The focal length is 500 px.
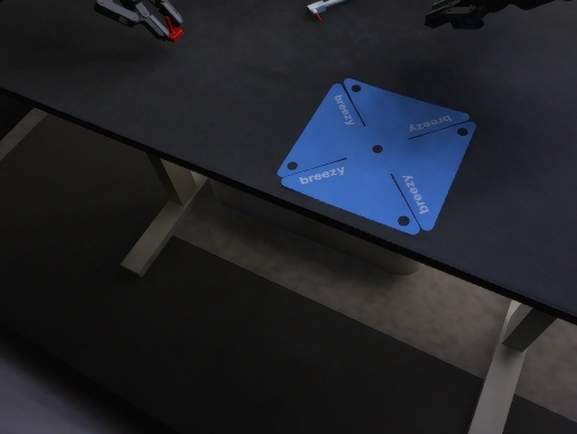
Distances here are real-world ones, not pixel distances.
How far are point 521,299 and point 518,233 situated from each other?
0.078 metres

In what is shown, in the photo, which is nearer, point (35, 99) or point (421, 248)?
point (421, 248)

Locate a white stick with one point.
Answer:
(313, 7)

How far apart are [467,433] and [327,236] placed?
60.3cm

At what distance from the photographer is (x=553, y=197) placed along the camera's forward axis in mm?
600

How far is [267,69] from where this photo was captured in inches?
30.05

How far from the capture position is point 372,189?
62.9cm

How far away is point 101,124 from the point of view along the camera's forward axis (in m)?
0.732

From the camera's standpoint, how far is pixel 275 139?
0.687 metres

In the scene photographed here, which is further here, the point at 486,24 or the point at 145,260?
the point at 145,260

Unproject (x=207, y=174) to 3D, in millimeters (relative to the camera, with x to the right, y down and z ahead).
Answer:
(-112, -59, 688)

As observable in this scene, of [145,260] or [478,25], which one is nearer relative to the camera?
[478,25]

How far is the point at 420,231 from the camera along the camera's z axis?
0.591 m

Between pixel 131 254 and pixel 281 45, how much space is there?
915mm

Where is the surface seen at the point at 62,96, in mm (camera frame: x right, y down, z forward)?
(-349, -186, 772)

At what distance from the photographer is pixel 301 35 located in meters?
0.799

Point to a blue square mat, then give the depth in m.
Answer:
(339, 187), 0.635 m

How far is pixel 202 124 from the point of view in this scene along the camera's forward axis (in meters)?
0.714

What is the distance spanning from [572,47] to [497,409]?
2.725 feet
